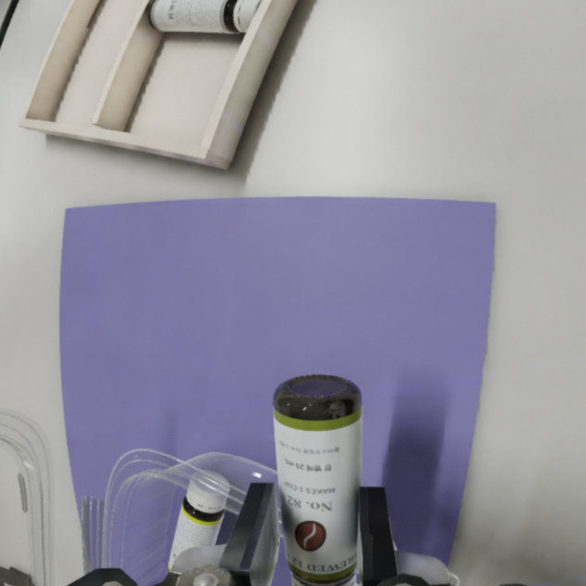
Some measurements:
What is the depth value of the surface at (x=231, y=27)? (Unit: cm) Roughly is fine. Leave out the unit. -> 19
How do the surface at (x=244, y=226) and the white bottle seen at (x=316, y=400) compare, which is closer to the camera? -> white bottle seen at (x=316, y=400)
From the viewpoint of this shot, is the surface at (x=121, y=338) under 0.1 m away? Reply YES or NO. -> NO
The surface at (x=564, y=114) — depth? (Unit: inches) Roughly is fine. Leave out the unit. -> 6
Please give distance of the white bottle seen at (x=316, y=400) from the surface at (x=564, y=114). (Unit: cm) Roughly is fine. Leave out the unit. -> 17
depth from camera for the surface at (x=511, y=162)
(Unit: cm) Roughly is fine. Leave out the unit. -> 16
